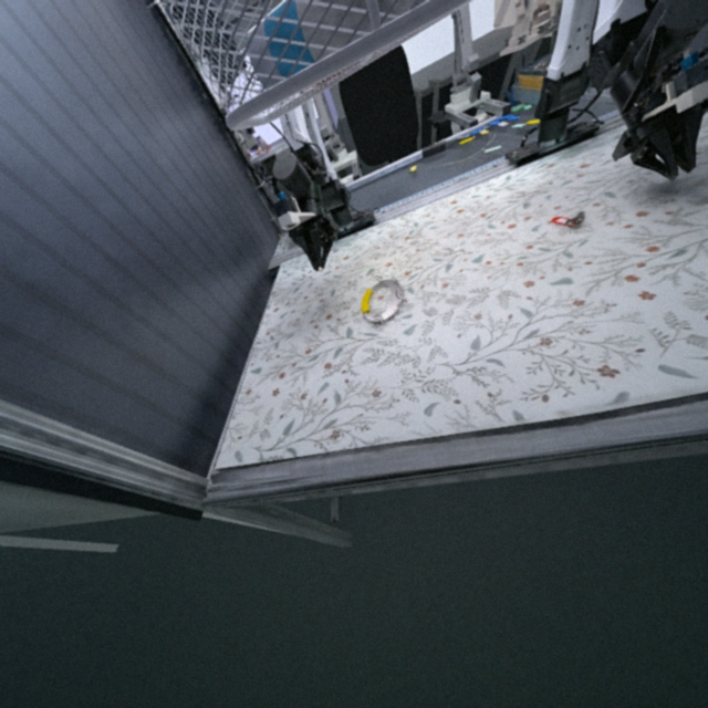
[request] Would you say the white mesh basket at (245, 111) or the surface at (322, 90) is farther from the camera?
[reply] The surface at (322, 90).
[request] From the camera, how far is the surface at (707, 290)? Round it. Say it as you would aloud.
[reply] Thirty-three centimetres.
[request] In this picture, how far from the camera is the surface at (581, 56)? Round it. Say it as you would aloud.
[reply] Fifty-five centimetres.
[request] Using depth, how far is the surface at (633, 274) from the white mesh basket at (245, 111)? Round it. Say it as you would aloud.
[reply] Fifty-five centimetres.
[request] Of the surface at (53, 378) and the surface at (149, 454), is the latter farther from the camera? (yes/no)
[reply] Yes.
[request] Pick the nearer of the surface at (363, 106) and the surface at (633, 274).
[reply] The surface at (633, 274).
